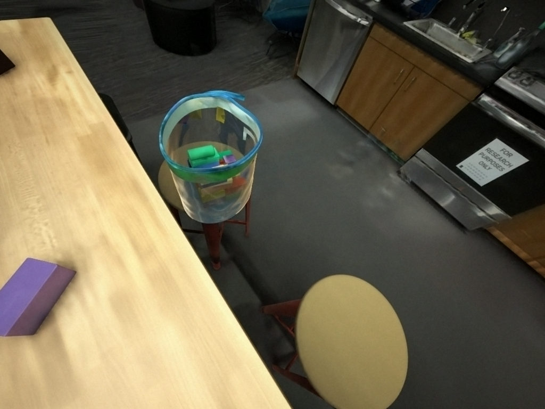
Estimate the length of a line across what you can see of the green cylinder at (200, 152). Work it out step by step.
Actual size ≈ 7.4 cm
Opposite edges: (188, 155), (214, 150)
Size in pixels = √((214 − 188)² + (155 − 150)²) = 26 px
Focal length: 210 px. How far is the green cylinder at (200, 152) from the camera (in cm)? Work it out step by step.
Distance = focal length × actual size / size in pixels = 210 × 7.4 / 26 = 59.8 cm
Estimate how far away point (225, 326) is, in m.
0.282
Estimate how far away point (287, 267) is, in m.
1.343
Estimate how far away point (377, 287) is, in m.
1.383
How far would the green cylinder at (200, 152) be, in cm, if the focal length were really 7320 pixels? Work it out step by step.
Distance = focal length × actual size / size in pixels = 7320 × 7.4 / 26 = 2083.4 cm
